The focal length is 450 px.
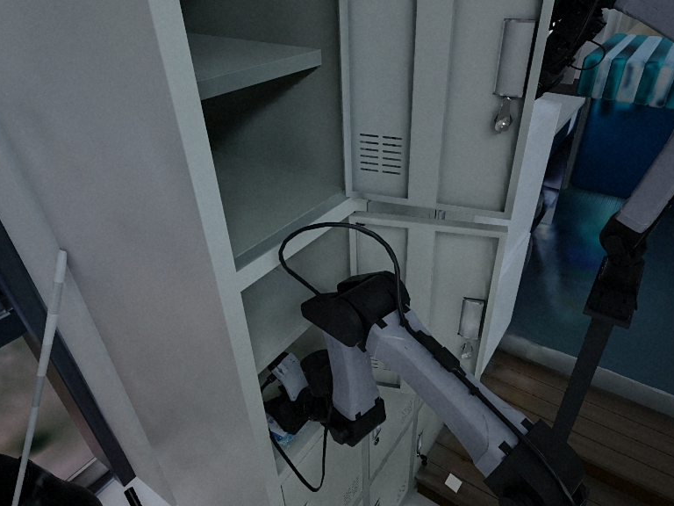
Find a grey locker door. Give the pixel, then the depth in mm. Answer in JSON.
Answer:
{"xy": [482, 105], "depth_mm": 592}

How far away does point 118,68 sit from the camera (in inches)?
18.03

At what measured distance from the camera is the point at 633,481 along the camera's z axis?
1.506 meters

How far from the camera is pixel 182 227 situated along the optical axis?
0.532 m

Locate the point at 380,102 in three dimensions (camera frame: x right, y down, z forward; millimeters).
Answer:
(64, -216, 643)

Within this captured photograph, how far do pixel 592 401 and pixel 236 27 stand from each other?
1.877 metres

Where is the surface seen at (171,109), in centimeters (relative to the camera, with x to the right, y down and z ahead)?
(-15.3, -13.4, 43.7)

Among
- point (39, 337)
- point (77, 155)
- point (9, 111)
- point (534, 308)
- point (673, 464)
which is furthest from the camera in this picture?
point (534, 308)

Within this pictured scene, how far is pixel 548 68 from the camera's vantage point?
76.6 cm

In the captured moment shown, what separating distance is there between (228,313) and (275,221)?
155 millimetres

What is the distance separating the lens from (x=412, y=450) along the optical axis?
1.561 meters

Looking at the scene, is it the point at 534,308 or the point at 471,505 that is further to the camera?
the point at 534,308

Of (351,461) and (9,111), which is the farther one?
(351,461)

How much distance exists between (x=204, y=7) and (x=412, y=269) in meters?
0.548

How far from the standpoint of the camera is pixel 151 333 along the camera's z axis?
0.757 metres

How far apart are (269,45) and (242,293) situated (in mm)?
465

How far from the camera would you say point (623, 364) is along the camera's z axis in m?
1.797

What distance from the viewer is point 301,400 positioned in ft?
2.667
